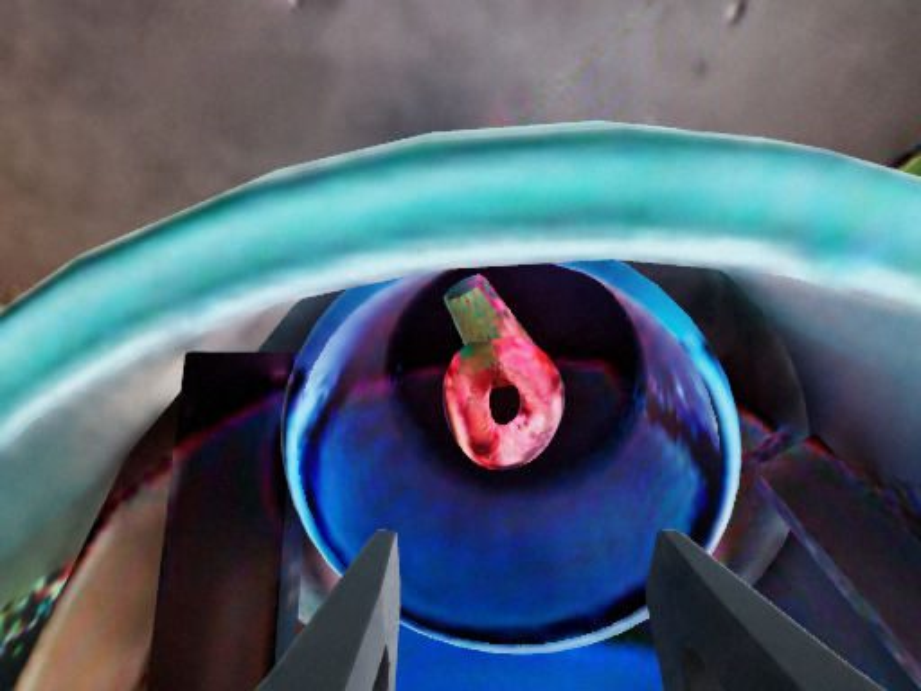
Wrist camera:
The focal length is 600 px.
1. What's the approach-axis offset to the spot at pixel x=128, y=421 from the fingertips, in mm? Answer in a sentence.
Only counting the approach direction, the spot at pixel x=128, y=421 is forward of the fingertip plane by 43 mm.
2. Could you estimate how far the spot at pixel x=391, y=378 is from the camera, in mm? Answer in a sentence.
Measured from the camera, the spot at pixel x=391, y=378 is 167 mm away.
3. Determine if the end effector, advanced 40 mm along its pointing direction, would still be short of the spot at pixel x=511, y=506. Return a boolean.
true
4. do i go right to grab the spot at pixel x=128, y=421? Return a boolean.
false
5. How far left or right should I steer the arm to line up with the spot at pixel x=391, y=378, in mm? Answer in a sentence.
The sideways correction needed to align the end effector with the spot at pixel x=391, y=378 is 29 mm to the left.
